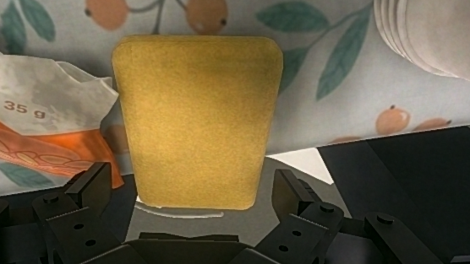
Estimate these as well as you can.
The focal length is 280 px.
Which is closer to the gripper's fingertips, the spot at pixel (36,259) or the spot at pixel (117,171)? Should be the spot at pixel (117,171).
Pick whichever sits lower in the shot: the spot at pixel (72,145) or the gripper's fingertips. The gripper's fingertips are lower in the shot.
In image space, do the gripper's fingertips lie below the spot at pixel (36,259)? No.
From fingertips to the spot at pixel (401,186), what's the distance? Looks like 271 mm.
